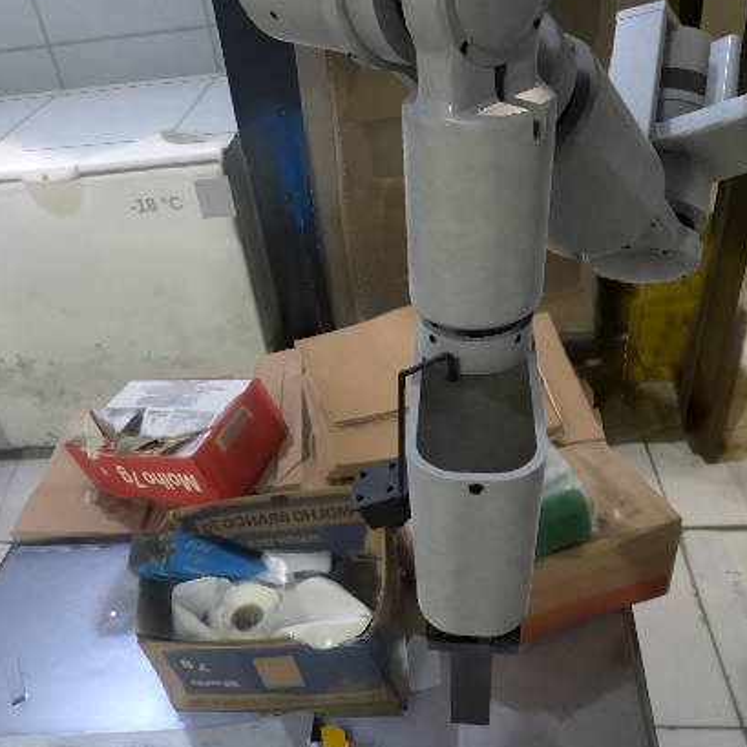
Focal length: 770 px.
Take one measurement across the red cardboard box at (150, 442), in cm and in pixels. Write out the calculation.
Physical size ≈ 25.3 cm
Endpoints: (64, 444), (282, 440)
Size in pixels = √((282 - 64)² + (444 - 440)²) = 218 px
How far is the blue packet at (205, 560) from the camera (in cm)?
72.0
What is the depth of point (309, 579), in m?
0.62
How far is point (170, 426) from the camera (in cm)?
82.7
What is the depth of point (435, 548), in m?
0.28
